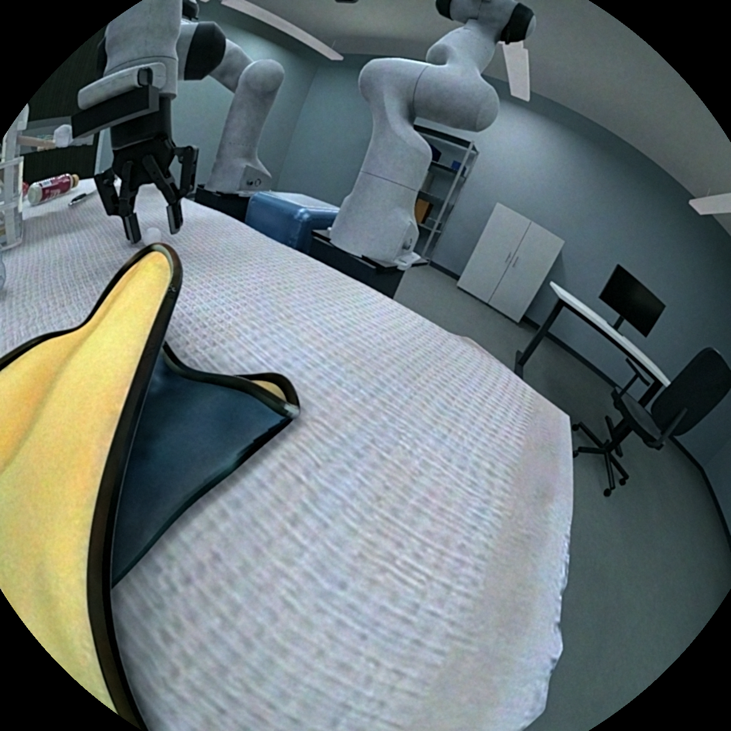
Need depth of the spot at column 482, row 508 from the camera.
roughly 16 cm
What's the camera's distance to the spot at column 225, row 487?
roughly 12 cm
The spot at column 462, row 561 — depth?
roughly 12 cm
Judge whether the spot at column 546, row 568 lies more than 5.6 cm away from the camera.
yes
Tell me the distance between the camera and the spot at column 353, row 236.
roughly 47 cm
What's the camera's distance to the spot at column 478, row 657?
roughly 8 cm
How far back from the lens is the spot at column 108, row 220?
roughly 31 cm
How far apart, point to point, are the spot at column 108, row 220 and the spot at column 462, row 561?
roughly 61 cm
